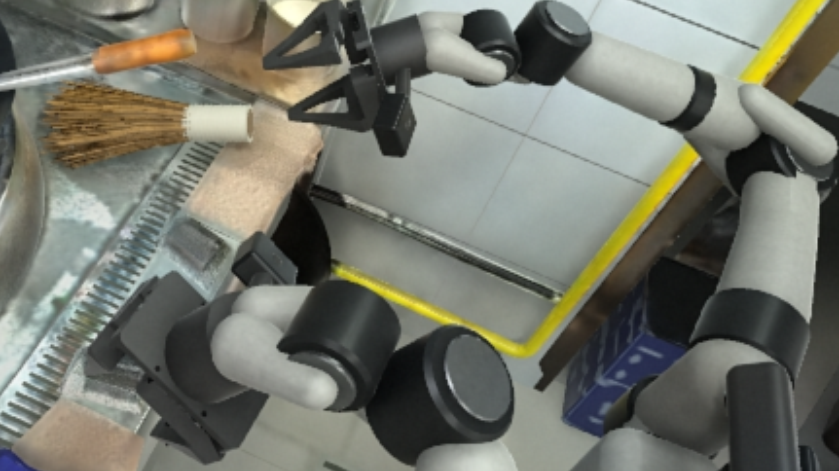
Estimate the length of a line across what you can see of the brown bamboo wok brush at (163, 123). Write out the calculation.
Physical size: about 24.2 cm
Edges: (50, 123), (252, 123)
Size in the image = 252 - 50 = 202 px
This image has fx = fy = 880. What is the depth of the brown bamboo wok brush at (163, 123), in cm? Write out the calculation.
Distance from the camera = focal length * physical size / size in the image = 880 * 24.2 / 202 = 105.4 cm
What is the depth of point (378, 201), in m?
1.70
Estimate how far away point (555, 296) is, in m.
1.67
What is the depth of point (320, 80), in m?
1.19
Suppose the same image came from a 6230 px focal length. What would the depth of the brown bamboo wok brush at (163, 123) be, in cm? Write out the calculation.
Distance from the camera = focal length * physical size / size in the image = 6230 * 24.2 / 202 = 746.4 cm
